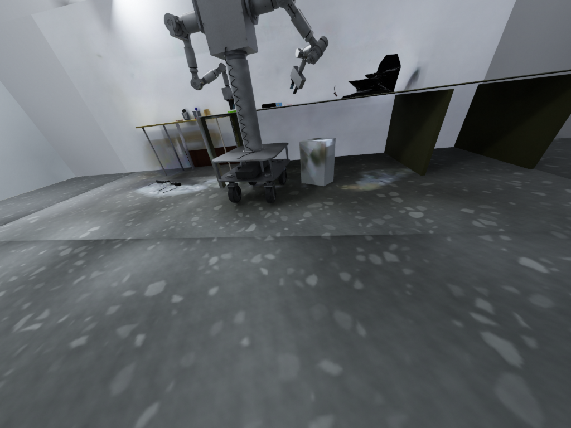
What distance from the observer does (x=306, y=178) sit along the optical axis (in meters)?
1.799

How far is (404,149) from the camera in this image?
1.970 metres

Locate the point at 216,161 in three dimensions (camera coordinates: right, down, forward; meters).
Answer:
(-0.535, -0.409, 1.328)

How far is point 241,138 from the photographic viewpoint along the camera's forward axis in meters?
2.585

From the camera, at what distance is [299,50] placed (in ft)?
4.124

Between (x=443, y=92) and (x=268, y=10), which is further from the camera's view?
(x=443, y=92)

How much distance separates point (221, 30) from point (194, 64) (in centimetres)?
38.3

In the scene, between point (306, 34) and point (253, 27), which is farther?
point (253, 27)

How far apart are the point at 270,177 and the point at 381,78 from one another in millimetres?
1324

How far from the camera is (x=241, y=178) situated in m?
1.387

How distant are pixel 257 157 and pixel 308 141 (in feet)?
1.928

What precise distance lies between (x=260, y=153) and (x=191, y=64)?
0.831m

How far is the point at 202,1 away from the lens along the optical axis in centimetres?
101.9

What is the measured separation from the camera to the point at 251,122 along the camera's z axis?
135.3 cm

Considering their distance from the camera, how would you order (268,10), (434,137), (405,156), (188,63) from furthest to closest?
(405,156)
(434,137)
(188,63)
(268,10)

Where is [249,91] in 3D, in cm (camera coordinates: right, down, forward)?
(-26.5, -90.7, 126.1)

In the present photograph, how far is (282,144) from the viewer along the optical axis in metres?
1.642
